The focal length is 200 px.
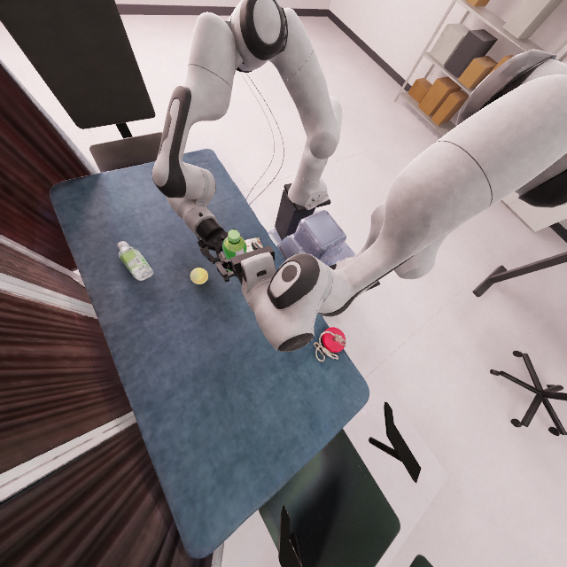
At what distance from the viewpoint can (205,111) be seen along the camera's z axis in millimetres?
502

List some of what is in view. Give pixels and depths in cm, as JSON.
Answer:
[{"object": "red round toy", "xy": [327, 344], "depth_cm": 77.1}, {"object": "clear plastic bottle", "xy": [131, 260], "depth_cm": 69.7}]

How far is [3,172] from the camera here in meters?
0.737

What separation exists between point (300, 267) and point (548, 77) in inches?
12.80

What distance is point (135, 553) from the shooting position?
457 millimetres

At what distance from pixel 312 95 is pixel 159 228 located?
737 mm

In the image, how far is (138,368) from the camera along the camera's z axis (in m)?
0.643

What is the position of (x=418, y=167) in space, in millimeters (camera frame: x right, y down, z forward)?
(170, -145, 246)

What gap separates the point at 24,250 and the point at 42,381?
0.887 meters

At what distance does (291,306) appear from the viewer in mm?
334

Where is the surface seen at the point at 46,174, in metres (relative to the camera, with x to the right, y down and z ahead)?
(-0.979, -0.452, 0.807)

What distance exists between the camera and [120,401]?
79.2 centimetres

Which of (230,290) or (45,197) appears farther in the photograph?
(45,197)

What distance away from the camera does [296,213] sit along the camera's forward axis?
1027 millimetres

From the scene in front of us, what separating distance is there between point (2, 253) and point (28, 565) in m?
1.012

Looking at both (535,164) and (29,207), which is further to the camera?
(29,207)

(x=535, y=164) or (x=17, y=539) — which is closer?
(x=535, y=164)

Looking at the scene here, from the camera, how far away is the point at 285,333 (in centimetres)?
32.5
